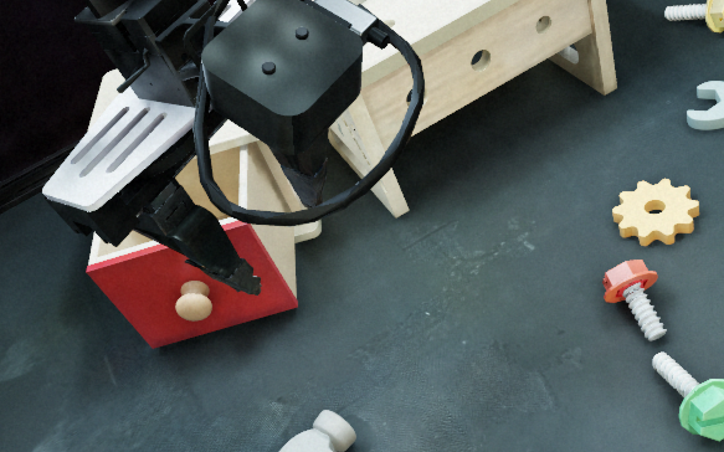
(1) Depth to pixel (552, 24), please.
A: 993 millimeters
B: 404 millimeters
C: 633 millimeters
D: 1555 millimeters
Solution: C
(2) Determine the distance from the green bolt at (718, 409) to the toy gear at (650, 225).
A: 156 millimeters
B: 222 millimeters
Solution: A
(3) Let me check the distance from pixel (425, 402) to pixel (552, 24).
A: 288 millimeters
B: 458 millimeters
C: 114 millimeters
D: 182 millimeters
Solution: A
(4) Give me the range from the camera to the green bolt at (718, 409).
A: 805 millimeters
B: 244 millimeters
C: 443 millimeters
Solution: C
